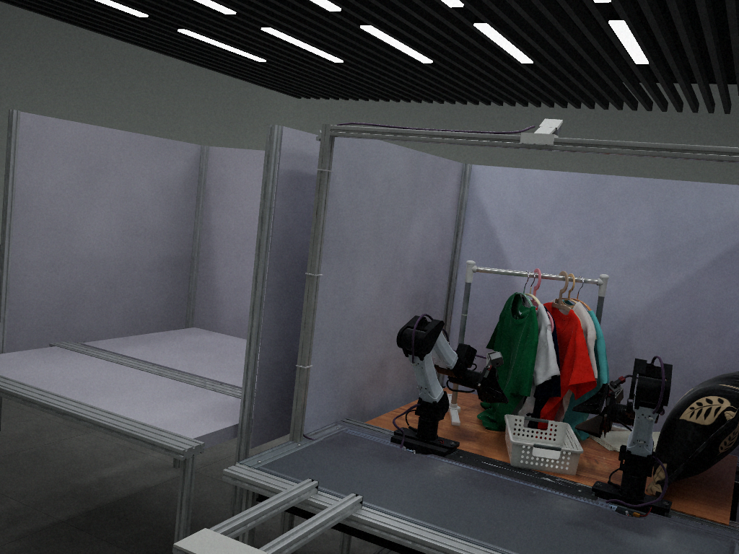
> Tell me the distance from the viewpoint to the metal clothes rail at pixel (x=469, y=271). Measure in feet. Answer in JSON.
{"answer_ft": 8.4}
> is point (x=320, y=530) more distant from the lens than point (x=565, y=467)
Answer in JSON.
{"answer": false}
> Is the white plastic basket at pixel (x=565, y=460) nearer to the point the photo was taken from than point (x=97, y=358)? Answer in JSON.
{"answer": true}
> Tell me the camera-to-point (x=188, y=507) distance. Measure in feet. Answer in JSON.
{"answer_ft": 6.6}
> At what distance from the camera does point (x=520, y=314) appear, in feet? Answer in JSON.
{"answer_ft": 8.4}
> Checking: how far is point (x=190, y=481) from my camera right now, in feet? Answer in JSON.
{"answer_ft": 6.6}
